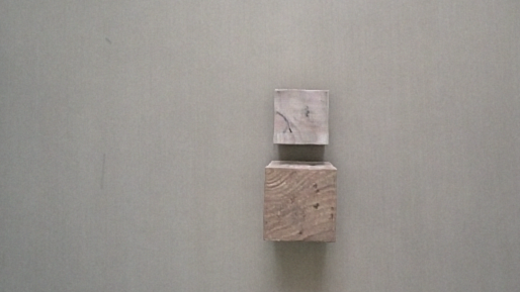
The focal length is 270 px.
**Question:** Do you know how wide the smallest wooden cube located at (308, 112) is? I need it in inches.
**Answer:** about 1.5 in

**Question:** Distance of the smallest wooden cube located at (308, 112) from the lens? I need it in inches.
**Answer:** about 7.8 in

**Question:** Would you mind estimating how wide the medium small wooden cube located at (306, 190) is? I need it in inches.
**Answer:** about 1.9 in

